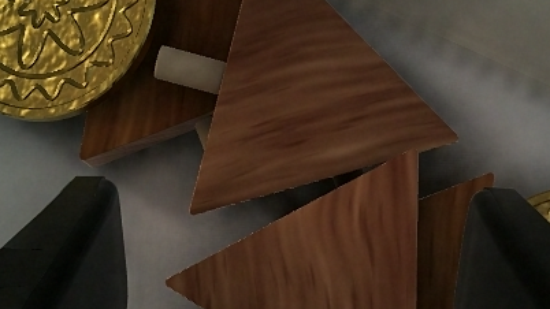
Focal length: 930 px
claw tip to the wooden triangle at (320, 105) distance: 29 mm
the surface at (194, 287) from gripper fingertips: 22 mm
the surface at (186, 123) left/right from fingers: left by 18 mm
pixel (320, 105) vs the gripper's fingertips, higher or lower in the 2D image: higher
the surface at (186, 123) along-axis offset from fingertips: 35 mm
